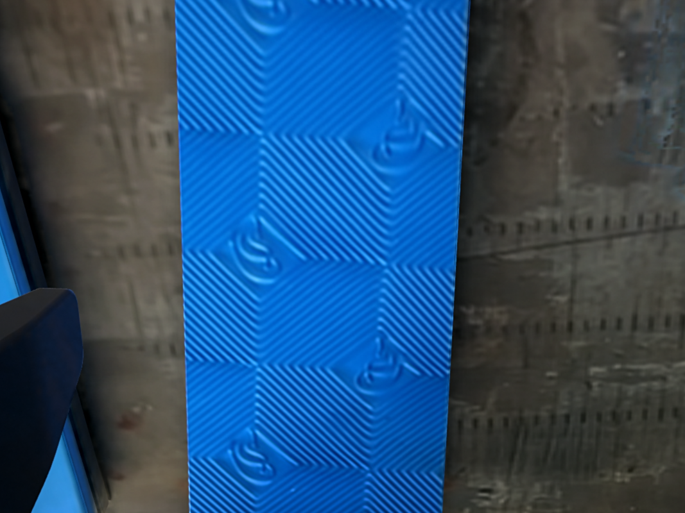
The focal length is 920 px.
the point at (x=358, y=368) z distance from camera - 26.4 cm
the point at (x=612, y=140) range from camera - 25.8 cm
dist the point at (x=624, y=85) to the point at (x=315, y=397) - 12.4 cm
